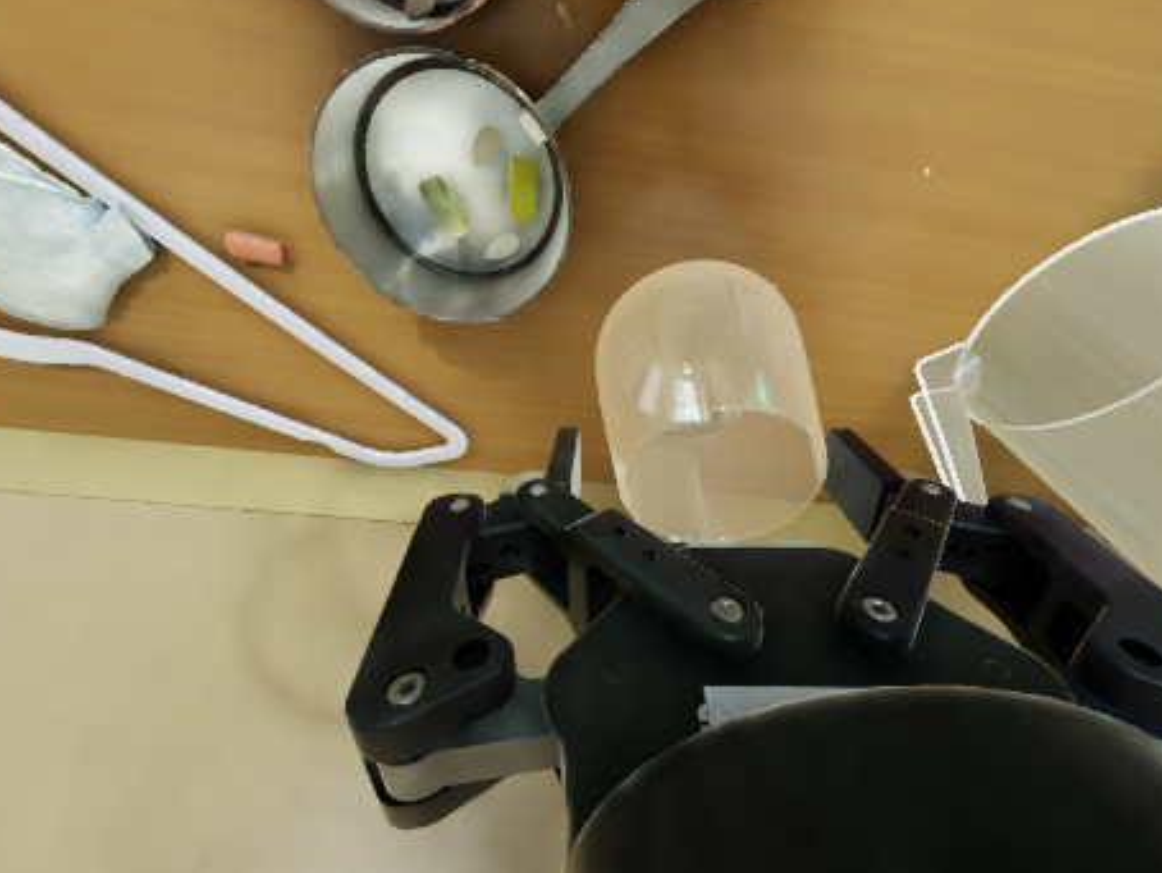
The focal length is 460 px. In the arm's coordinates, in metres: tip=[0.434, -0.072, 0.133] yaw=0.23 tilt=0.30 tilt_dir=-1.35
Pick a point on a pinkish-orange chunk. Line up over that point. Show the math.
Pinkish-orange chunk: pixel (246, 247)
Going straight down, the gripper lands at: (676, 329)
Error right in the image ≈ -0.191 m
Error up in the image ≈ 0.039 m
Image right, in the arm's axes = (cos(yaw), sin(yaw)) = (cos(0.23), sin(0.23)) = (0.974, 0.228)
Image up, in the arm's axes = (-sin(yaw), cos(yaw)) = (-0.228, 0.974)
Move = error right × image right + error up × image up = -0.191 × (0.974, 0.228) + 0.039 × (-0.228, 0.974) = (-0.195, -0.006) m
Target = tip + move = (0.434, -0.072) + (-0.195, -0.006) = (0.239, -0.078) m
Distance to move = √((-0.195)² + (-0.006)²) = 0.195 m
Lined up before moving (within 0.02 m)? 0.195 ≥ 0.02, so no
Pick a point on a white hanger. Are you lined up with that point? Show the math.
White hanger: pixel (349, 362)
Going straight down, the gripper lands at: (676, 329)
Error right in the image ≈ -0.170 m
Error up in the image ≈ -0.021 m
Image right, in the arm's axes = (cos(yaw), sin(yaw)) = (cos(0.23), sin(0.23)) = (0.974, 0.228)
Image up, in the arm's axes = (-sin(yaw), cos(yaw)) = (-0.228, 0.974)
Move = error right × image right + error up × image up = -0.170 × (0.974, 0.228) + (-0.021) × (-0.228, 0.974) = (-0.161, -0.059) m
Target = tip + move = (0.434, -0.072) + (-0.161, -0.059) = (0.273, -0.131) m
Distance to move = √((-0.161)² + (-0.059)²) = 0.171 m
Lined up (within 0.02 m)? 0.171 ≥ 0.02, so no
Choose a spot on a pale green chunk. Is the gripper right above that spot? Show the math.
Pale green chunk: pixel (446, 200)
Going straight down, the gripper lands at: (676, 329)
Error right in the image ≈ -0.098 m
Error up in the image ≈ 0.060 m
Image right, in the arm's axes = (cos(yaw), sin(yaw)) = (cos(0.23), sin(0.23)) = (0.974, 0.228)
Image up, in the arm's axes = (-sin(yaw), cos(yaw)) = (-0.228, 0.974)
Move = error right × image right + error up × image up = -0.098 × (0.974, 0.228) + 0.060 × (-0.228, 0.974) = (-0.109, 0.036) m
Target = tip + move = (0.434, -0.072) + (-0.109, 0.036) = (0.325, -0.036) m
Distance to move = √((-0.109)² + 0.036²) = 0.115 m
Lined up (within 0.02 m)? 0.115 ≥ 0.02, so no
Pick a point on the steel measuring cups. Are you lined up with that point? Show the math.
Steel measuring cups: pixel (359, 170)
Going straight down, the gripper lands at: (676, 329)
Error right in the image ≈ -0.130 m
Error up in the image ≈ 0.069 m
Image right, in the arm's axes = (cos(yaw), sin(yaw)) = (cos(0.23), sin(0.23)) = (0.974, 0.228)
Image up, in the arm's axes = (-sin(yaw), cos(yaw)) = (-0.228, 0.974)
Move = error right × image right + error up × image up = -0.130 × (0.974, 0.228) + 0.069 × (-0.228, 0.974) = (-0.142, 0.038) m
Target = tip + move = (0.434, -0.072) + (-0.142, 0.038) = (0.292, -0.034) m
Distance to move = √((-0.142)² + 0.038²) = 0.147 m
Lined up (within 0.02 m)? 0.147 ≥ 0.02, so no
